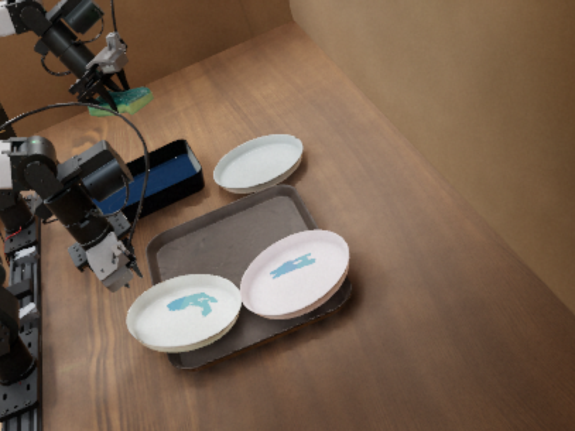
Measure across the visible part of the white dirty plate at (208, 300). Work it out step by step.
True span ≈ 17.7 cm
Edge pixels: (128, 313), (238, 313)
Span in pixels = 238 - 128 = 110 px
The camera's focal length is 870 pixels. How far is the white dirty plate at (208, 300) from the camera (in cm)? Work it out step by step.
Distance = focal length * true span / span in pixels = 870 * 17.7 / 110 = 140.0 cm
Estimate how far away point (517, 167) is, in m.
1.110
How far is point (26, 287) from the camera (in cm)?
161.0
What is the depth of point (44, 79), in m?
2.250
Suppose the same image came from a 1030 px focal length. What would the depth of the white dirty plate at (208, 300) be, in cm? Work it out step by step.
Distance = focal length * true span / span in pixels = 1030 * 17.7 / 110 = 165.7 cm
